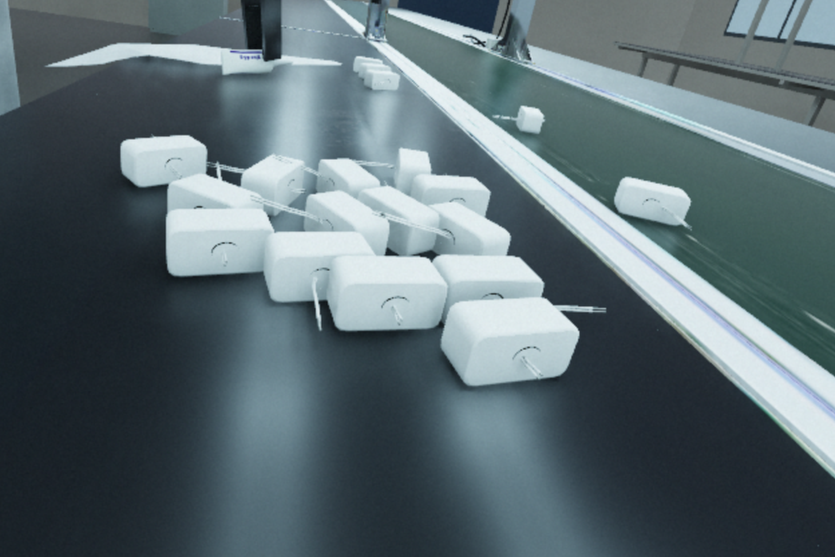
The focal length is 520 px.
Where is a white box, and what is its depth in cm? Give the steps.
Pixel: (414, 284)
Opposite edges: (326, 293), (446, 293)
Span in pixels = 446 - 326 = 120 px
Actual span ≈ 4.2 cm
Distance from the camera = focal length × actual span / span in pixels = 520 × 4.2 / 120 = 18.2 cm
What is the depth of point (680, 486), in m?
0.138
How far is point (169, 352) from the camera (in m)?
0.156
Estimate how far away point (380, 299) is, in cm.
17.5
